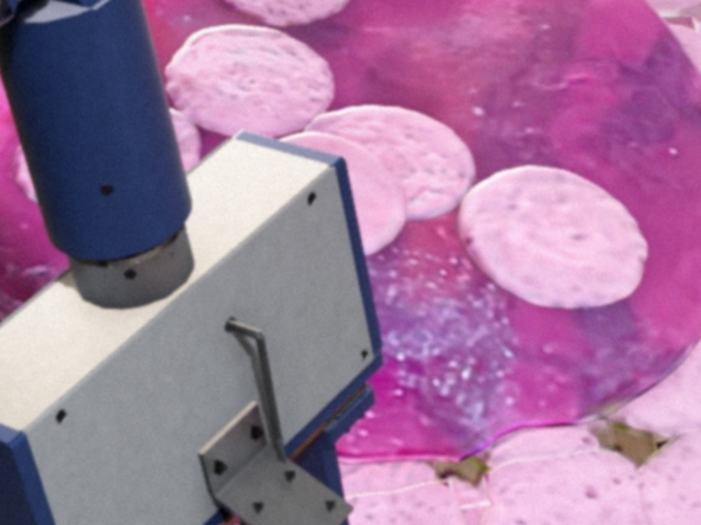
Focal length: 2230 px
**Question:** Could you check if the pink disc located at (559, 241) is closer to the camera than 200 cm? Format: JSON
**Answer:** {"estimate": true}

**Question:** Is the spot at (240, 61) nearer to the point the photo was taken from than the spot at (105, 269)? Format: JSON
**Answer:** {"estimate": false}

**Question:** What's the range from the camera to the spot at (358, 144)? [centimeters] Format: JSON
**Answer:** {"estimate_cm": 100.8}

**Question:** Estimate the distance from the camera to the spot at (676, 224). [centimeters] Format: JSON
**Answer:** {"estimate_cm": 101.3}

**Question:** Tell me the distance from the camera to the spot at (675, 55). [centimeters] Format: JSON
**Answer:** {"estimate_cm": 109.0}

